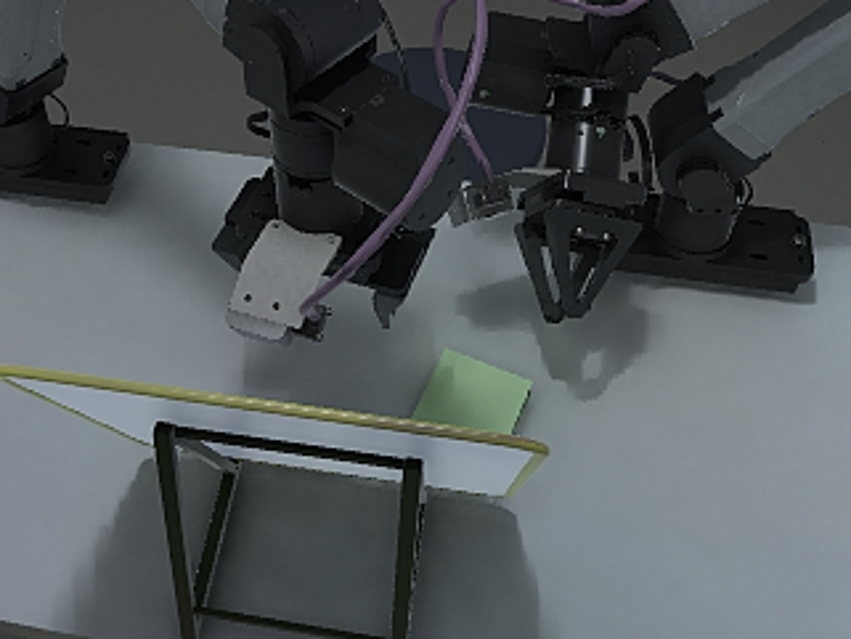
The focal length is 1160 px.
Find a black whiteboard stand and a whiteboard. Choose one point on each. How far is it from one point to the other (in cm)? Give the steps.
Black whiteboard stand: pixel (178, 547), depth ≈ 74.7 cm
Whiteboard: pixel (110, 399), depth ≈ 62.7 cm
Offset across the image ≈ 11.6 cm
Depth offset = 74.7 - 62.7 = 12.0 cm
Total distance = √(offset across the image² + depth offset²) = √(11.6² + 12.0²) = 16.7 cm
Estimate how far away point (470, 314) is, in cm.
101.5
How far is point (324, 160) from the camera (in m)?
0.719
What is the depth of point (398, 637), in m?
0.762
